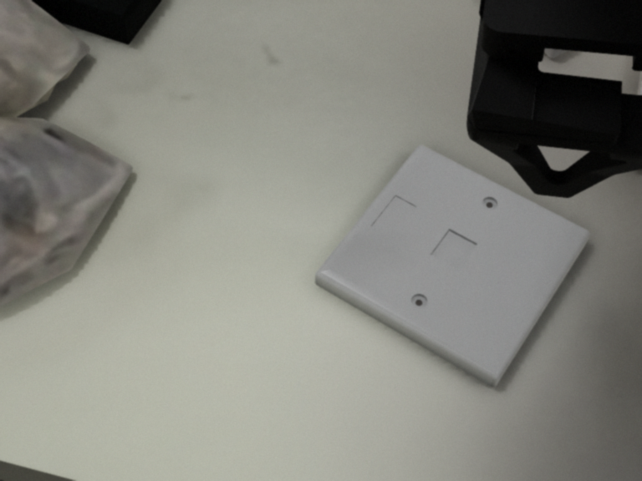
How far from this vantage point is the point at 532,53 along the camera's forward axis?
0.991 ft

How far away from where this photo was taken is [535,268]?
43.0 cm

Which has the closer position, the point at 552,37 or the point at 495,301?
the point at 552,37

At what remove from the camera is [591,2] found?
0.298 m

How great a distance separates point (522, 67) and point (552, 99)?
0.046 feet

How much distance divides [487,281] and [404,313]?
0.040m

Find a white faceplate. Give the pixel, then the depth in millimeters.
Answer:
(461, 304), 419 millimeters

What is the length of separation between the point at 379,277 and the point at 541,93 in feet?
0.447

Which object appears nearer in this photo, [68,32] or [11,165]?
[11,165]

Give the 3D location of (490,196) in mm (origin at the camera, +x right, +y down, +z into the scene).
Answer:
(76, -20, 451)

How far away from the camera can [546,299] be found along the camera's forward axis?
423mm

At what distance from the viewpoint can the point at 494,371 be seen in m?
0.402

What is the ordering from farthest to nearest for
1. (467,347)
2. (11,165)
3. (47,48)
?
(47,48) > (11,165) > (467,347)

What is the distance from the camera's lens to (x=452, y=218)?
0.444 metres

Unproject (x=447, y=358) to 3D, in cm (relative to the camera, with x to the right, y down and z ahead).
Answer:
(5.2, 4.8, 41.2)

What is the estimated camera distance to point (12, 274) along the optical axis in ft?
1.375

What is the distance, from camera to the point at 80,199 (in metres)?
0.444

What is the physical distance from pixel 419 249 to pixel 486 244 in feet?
0.097
